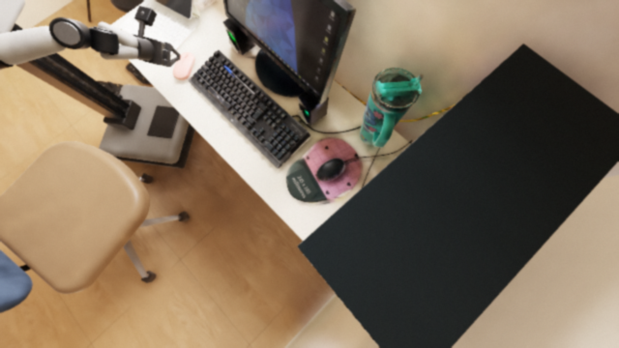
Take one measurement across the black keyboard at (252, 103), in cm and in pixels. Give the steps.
Physical size ≈ 14.7 cm
Opposite edges: (233, 124), (264, 92)
Apparent size = √((264 - 233)² + (124 - 92)²) = 45 px
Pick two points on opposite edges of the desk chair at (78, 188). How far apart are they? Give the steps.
Physical size ≈ 64.1 cm
Opposite edges: (69, 141), (97, 278)
Apparent size = √((97 - 69)² + (278 - 141)²) = 140 px
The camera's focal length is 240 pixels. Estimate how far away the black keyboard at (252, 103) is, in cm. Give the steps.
Distance = focal length · physical size / apparent size = 240 · 14.7 / 45 = 78.4 cm
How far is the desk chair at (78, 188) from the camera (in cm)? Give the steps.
Distance = focal length · physical size / apparent size = 240 · 64.1 / 140 = 109.9 cm
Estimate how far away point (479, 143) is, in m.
0.326
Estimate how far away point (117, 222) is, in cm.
102.8
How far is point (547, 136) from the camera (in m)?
0.327
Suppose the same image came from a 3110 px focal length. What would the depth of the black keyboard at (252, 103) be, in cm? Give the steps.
Distance = focal length · physical size / apparent size = 3110 · 14.7 / 45 = 1015.9 cm
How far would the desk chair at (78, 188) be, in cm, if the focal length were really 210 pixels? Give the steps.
Distance = focal length · physical size / apparent size = 210 · 64.1 / 140 = 96.1 cm
